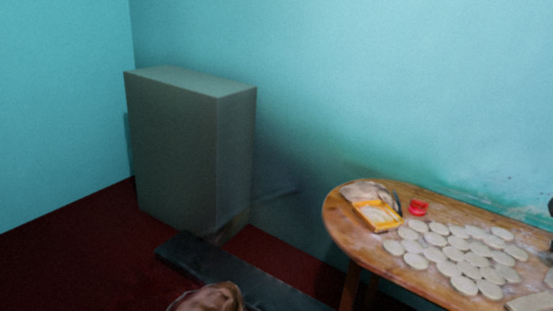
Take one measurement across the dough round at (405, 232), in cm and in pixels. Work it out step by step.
Real size ~ 7.8 cm
Opposite edges: (396, 232), (418, 234)
Size in pixels = sqrt((418 - 396)**2 + (234 - 232)**2) = 22 px
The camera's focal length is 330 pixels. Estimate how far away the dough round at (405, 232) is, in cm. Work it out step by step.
Distance = focal length * real size / size in pixels = 330 * 7.8 / 22 = 117.0 cm
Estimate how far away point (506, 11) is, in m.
1.139
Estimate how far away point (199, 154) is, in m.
1.766
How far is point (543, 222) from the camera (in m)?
1.280
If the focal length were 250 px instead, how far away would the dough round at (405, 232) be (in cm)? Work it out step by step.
Distance = focal length * real size / size in pixels = 250 * 7.8 / 22 = 88.6 cm
